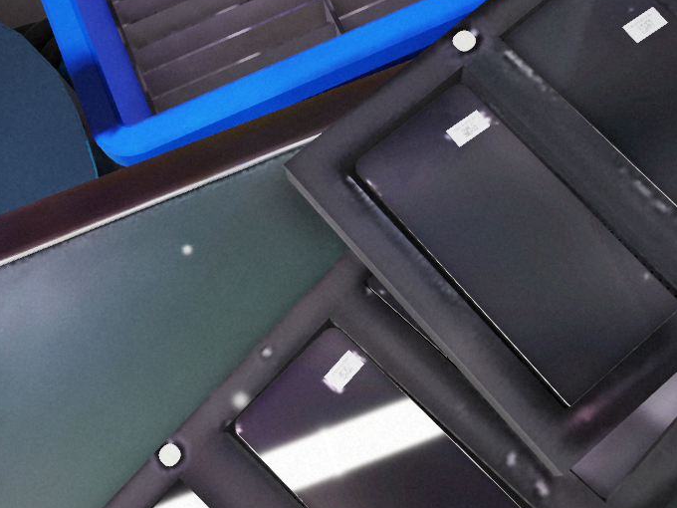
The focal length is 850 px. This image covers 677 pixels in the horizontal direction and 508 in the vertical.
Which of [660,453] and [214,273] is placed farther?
[214,273]

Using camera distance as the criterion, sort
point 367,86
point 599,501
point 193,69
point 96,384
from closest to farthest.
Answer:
1. point 599,501
2. point 96,384
3. point 367,86
4. point 193,69

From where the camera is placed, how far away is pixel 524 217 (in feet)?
1.440

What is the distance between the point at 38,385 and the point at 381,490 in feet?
0.658

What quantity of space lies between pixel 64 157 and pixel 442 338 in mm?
730

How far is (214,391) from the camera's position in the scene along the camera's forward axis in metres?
0.445

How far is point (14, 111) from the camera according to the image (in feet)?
3.396

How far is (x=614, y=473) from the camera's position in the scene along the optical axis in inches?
17.02

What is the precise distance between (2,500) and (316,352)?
0.628 ft

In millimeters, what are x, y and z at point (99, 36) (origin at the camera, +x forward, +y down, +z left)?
(577, -147, 162)

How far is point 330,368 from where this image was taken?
0.452m

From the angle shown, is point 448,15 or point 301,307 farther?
point 448,15

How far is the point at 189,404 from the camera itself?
1.544 feet

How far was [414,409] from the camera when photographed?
1.462 feet

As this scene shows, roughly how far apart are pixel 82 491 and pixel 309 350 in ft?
0.484

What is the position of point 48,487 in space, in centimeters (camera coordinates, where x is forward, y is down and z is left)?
(46.4, 12.8, 15.9)

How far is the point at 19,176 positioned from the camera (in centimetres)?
101.7

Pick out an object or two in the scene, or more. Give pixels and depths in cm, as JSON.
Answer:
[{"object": "black rectangular panel", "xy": [448, 161], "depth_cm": 45.0}]
